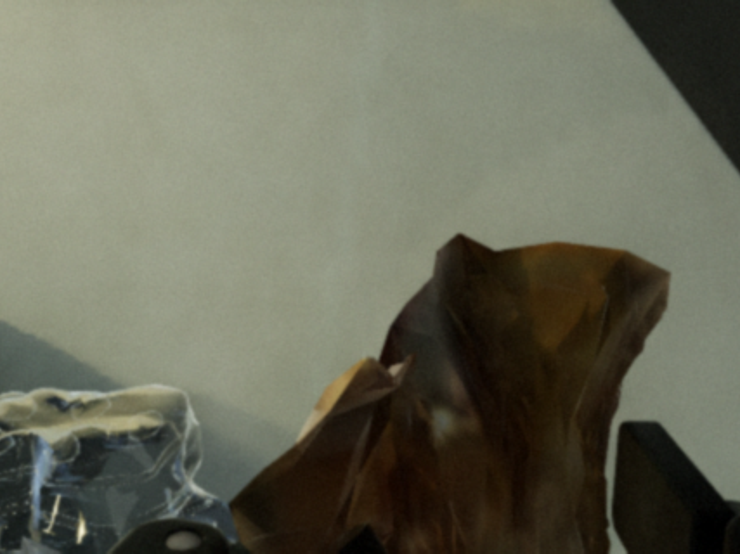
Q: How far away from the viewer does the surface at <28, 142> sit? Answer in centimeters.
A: Its depth is about 25.3cm.
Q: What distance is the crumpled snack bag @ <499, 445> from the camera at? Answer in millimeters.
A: 147mm, roughly.
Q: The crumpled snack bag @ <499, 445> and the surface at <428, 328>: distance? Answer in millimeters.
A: I'd say 23mm.
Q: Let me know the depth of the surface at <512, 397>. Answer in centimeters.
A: Somewhere near 14.9cm.
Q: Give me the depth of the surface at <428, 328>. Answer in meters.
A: Somewhere near 0.143m.
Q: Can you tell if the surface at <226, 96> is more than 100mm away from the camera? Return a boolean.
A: true
